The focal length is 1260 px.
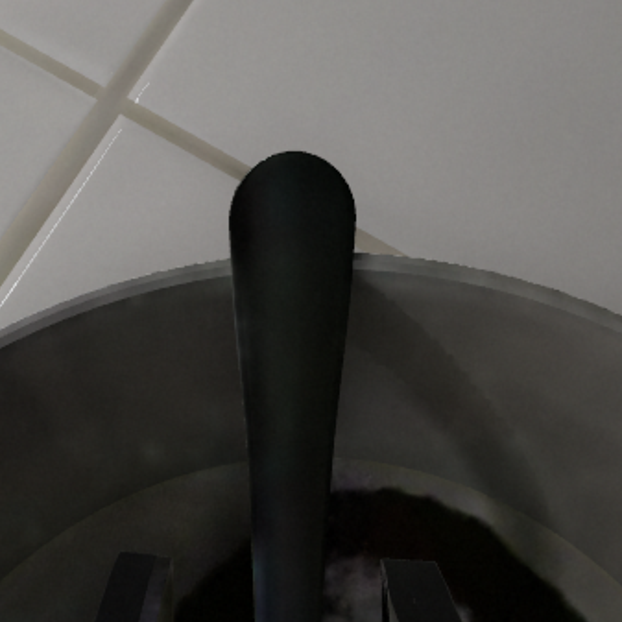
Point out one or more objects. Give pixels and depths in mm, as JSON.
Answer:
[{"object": "spoon", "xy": [279, 266], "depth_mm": 131}]

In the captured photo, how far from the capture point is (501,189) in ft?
0.683

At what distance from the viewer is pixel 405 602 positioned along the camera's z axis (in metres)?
0.137

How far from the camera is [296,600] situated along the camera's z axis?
0.140 m

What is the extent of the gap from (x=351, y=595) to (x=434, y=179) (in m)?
0.069

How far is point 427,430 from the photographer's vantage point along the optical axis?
16.4cm

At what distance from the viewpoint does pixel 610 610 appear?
0.171 meters

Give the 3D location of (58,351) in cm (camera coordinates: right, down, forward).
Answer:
(-2.7, 0.4, 13.4)

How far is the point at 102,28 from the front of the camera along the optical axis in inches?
8.34

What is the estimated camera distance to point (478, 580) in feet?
0.579

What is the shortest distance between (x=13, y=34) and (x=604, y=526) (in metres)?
0.124

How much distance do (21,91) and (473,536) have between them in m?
0.103

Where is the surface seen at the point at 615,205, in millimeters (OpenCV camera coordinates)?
(50, -17, 209)

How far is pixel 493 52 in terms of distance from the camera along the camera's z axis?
8.46 inches
